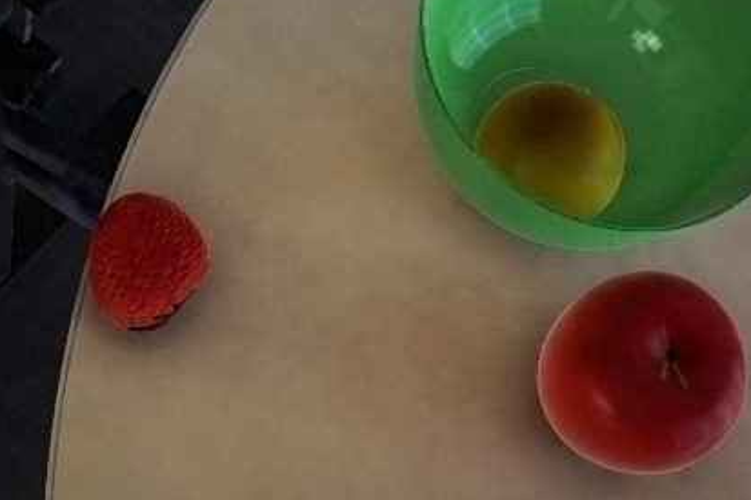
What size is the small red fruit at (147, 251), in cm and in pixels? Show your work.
Real size ≈ 4.7 cm
Edges: (99, 308), (184, 210)
Size in the image = √((184 − 99)² + (308 − 210)²) = 130 px
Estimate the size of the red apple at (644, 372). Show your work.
Real size ≈ 7.6 cm
Edges: (538, 372), (747, 372)
Size in the image = 747 − 538 = 209 px
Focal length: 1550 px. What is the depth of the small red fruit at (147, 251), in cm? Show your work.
Distance = focal length × real size ÷ size in the image = 1550 × 4.7 ÷ 130 = 56.0 cm
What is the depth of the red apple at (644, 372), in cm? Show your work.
Distance = focal length × real size ÷ size in the image = 1550 × 7.6 ÷ 209 = 56.4 cm
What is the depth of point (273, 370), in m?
0.599
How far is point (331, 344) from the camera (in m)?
0.608
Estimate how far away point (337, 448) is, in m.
0.593
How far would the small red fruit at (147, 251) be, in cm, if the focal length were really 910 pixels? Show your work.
Distance = focal length × real size ÷ size in the image = 910 × 4.7 ÷ 130 = 32.9 cm
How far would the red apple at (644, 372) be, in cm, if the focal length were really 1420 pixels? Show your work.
Distance = focal length × real size ÷ size in the image = 1420 × 7.6 ÷ 209 = 51.6 cm
